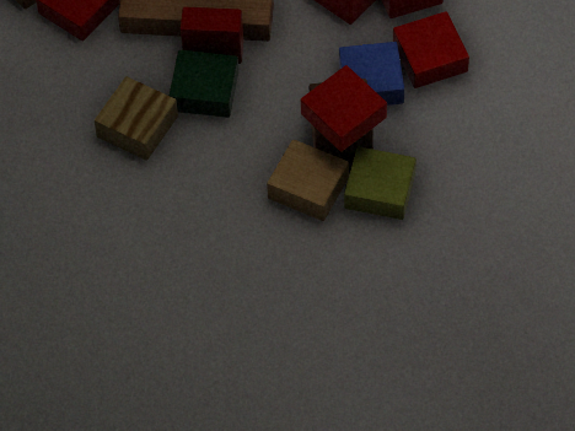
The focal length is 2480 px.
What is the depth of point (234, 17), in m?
1.22
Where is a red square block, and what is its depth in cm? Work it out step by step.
Pixel: (431, 42)
Opposite edges: (421, 18), (441, 79)
Size in pixels = √((441 − 421)² + (79 − 18)²) = 64 px
Physical size ≈ 3.3 cm
Distance = focal length × physical size / size in pixels = 2480 × 3.3 / 64 = 127.9 cm
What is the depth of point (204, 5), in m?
1.24
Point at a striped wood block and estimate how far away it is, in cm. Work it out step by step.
Pixel: (132, 118)
Opposite edges: (105, 103), (166, 132)
Size in pixels = √((166 − 105)² + (132 − 103)²) = 68 px
Physical size ≈ 3.3 cm
Distance = focal length × physical size / size in pixels = 2480 × 3.3 / 68 = 120.4 cm
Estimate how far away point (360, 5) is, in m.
1.25
